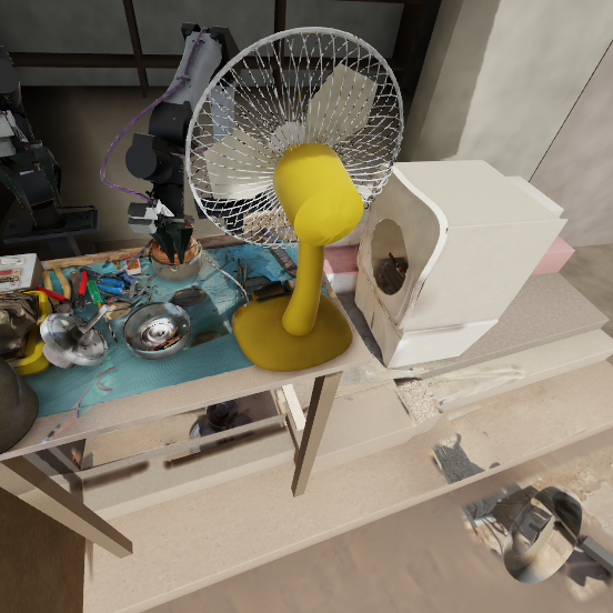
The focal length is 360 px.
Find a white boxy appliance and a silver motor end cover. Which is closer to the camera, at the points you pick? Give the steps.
White boxy appliance: pixel (463, 248), depth ≈ 123.0 cm
Silver motor end cover: pixel (143, 334), depth ≈ 74.9 cm
Compare the depths: 74.9 < 123.0
Closer to the camera: silver motor end cover
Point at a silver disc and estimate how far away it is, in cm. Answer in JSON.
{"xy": [76, 348], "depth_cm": 64.0}
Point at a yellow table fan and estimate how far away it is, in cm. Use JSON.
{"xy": [323, 203], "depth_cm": 43.4}
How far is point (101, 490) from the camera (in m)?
1.39
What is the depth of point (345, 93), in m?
0.47
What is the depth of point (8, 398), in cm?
54.7
